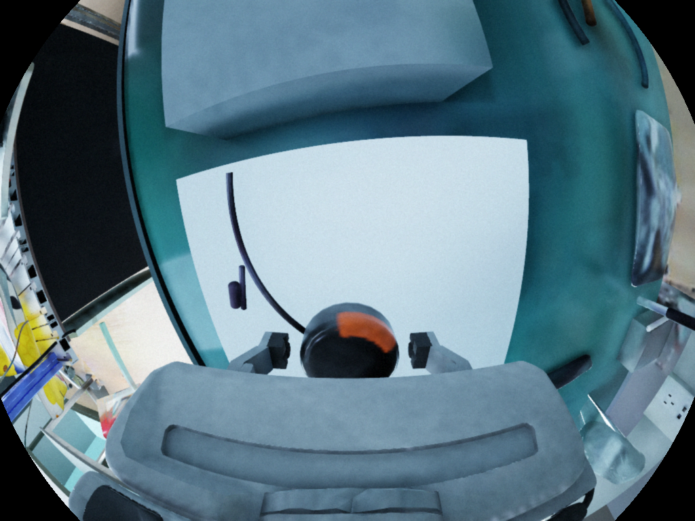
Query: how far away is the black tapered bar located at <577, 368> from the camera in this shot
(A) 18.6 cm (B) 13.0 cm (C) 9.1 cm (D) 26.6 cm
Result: (A)
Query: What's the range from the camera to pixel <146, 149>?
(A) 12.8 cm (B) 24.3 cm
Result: (A)
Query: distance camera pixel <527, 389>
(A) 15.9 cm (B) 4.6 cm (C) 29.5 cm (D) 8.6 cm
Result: (D)
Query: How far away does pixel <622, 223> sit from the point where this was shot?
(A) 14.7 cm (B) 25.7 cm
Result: (A)
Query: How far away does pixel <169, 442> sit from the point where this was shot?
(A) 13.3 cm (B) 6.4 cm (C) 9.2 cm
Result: (B)
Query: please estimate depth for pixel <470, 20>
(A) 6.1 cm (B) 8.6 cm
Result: (A)
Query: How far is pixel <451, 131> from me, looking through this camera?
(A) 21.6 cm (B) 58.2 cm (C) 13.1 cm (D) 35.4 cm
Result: (C)
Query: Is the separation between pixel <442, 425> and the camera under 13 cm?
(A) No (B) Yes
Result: (B)
